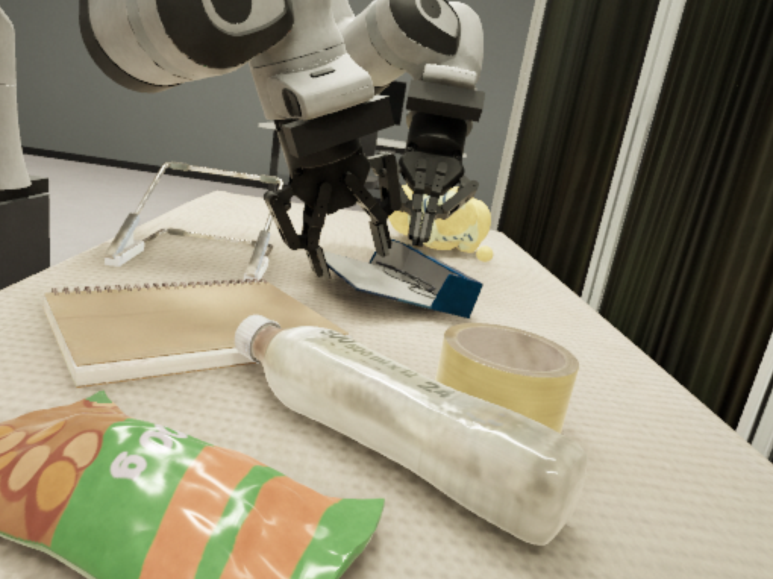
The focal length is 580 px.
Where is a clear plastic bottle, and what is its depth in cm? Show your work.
Position in the image: (417, 426)
Endpoints: (394, 460), (437, 382)
Apparent size = sqrt((437 - 394)^2 + (460 - 382)^2) = 89 px
Real size ≈ 5.0 cm
Distance from the camera = focal length * real size / apparent size = 580 * 5.0 / 89 = 32.6 cm
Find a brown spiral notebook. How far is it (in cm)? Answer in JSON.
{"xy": [128, 331], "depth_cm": 41.8}
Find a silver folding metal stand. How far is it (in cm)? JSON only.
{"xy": [128, 247], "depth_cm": 62.5}
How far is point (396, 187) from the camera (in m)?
0.590
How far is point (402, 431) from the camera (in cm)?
30.8
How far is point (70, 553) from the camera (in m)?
0.215
